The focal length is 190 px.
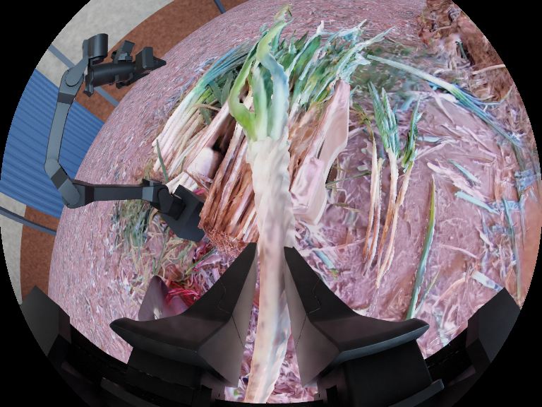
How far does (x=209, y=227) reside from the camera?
408 mm

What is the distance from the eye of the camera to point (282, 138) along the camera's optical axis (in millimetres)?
102

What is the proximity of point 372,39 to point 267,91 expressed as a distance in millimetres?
464

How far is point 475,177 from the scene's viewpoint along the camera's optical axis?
37.3 cm

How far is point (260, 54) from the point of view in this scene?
0.365ft

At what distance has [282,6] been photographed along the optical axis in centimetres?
18.8

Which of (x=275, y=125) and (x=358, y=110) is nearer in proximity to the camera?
(x=275, y=125)

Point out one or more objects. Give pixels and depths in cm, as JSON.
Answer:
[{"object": "long plant stalk", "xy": [272, 301], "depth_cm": 8.8}, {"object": "leafy plant", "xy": [219, 94], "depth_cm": 73.1}]

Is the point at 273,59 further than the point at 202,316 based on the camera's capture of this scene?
Yes

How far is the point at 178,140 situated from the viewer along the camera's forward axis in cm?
81.9

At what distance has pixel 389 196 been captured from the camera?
0.477m

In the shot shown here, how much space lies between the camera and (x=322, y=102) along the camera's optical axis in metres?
0.336

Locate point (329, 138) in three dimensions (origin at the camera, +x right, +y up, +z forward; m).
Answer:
(0.120, 0.132, 0.352)

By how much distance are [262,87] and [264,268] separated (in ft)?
0.391

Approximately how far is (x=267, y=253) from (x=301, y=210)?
196mm

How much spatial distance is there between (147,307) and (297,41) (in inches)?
38.44

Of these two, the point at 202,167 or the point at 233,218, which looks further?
the point at 202,167

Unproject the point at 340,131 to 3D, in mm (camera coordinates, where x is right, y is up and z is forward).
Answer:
(156, 162, 378)
